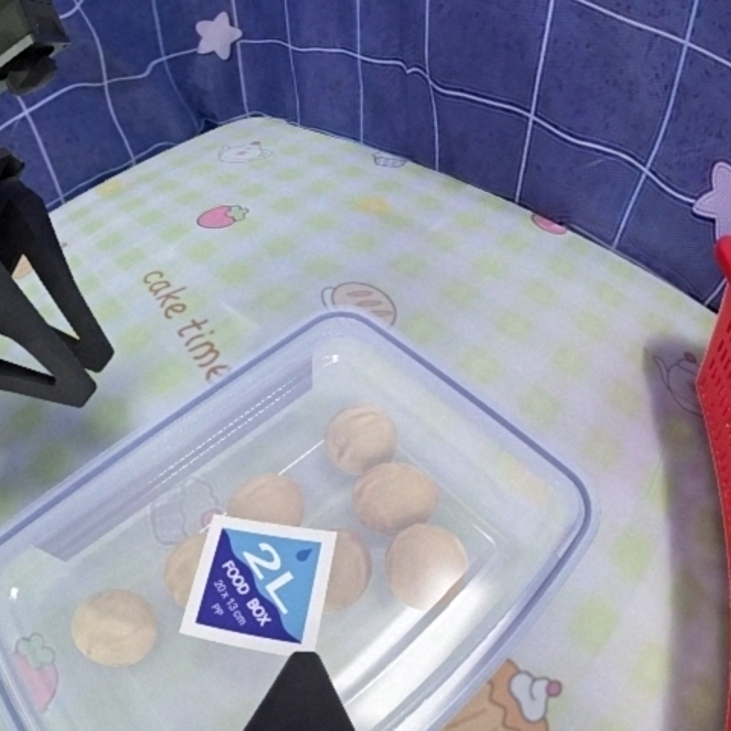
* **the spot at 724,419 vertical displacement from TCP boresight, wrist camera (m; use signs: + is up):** +0.009
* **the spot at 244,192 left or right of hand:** left
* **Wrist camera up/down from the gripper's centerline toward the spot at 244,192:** up
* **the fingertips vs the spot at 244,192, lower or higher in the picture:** lower
